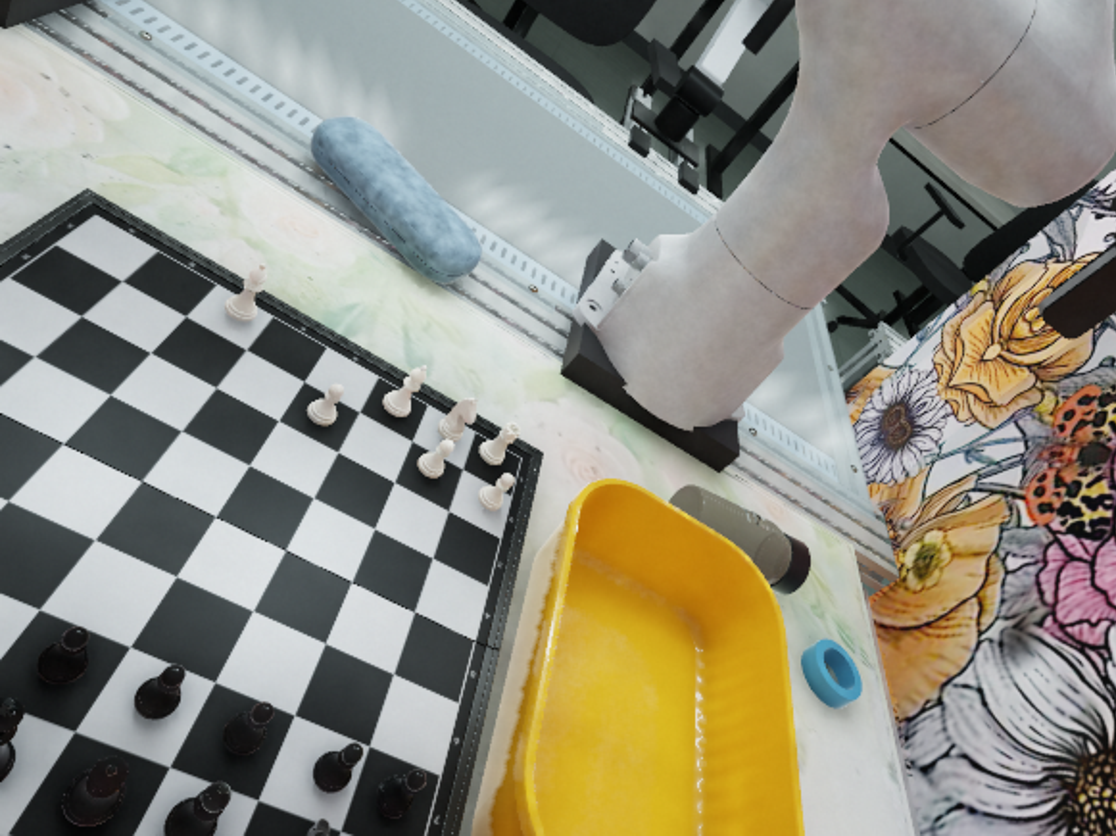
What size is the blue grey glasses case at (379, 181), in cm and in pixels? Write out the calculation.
Actual span ≈ 16.1 cm
Edges: (322, 121), (467, 274)
Apparent span = √((467 − 322)² + (274 − 121)²) = 211 px
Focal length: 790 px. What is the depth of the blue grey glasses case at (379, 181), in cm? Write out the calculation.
Distance from the camera = focal length × actual span ÷ apparent span = 790 × 16.1 ÷ 211 = 60.3 cm
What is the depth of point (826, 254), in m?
0.573
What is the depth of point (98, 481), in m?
0.350
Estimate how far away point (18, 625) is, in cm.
29.8
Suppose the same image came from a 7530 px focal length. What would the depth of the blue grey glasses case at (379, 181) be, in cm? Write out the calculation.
Distance from the camera = focal length × actual span ÷ apparent span = 7530 × 16.1 ÷ 211 = 574.6 cm
